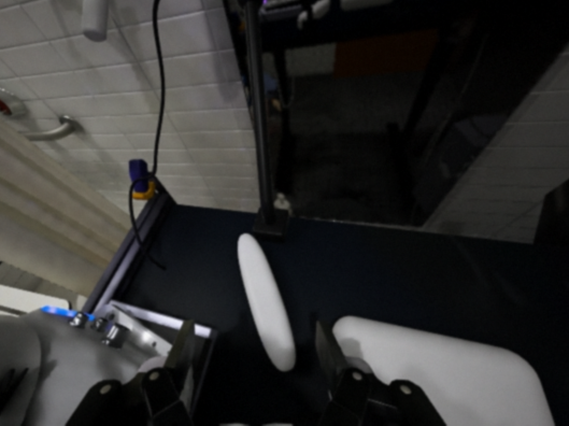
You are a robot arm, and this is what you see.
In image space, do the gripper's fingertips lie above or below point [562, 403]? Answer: The gripper's fingertips appear above point [562, 403] in the image.
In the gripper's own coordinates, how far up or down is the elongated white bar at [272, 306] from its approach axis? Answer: The gripper should go 0.058m down.
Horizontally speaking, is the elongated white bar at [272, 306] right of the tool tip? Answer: yep
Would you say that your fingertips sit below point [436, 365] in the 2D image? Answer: Nope.
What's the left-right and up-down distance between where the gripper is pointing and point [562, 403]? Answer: 0.290m to the right and 0.110m down, roughly.
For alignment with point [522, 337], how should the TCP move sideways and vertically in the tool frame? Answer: Shift it 0.289m to the right and 0.071m down.
